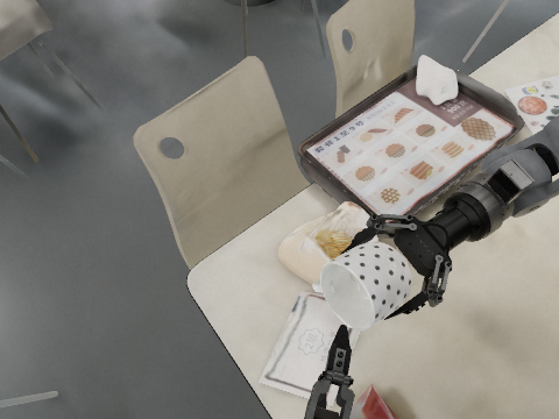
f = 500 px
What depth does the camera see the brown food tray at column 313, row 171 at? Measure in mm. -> approximately 1006 millimetres
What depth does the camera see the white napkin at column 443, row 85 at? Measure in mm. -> approximately 1086 millimetres
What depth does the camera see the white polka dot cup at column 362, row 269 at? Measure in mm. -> approximately 567 millimetres
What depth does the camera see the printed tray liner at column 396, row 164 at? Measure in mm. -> approximately 1006 millimetres
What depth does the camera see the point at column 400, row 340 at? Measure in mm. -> approximately 805 millimetres
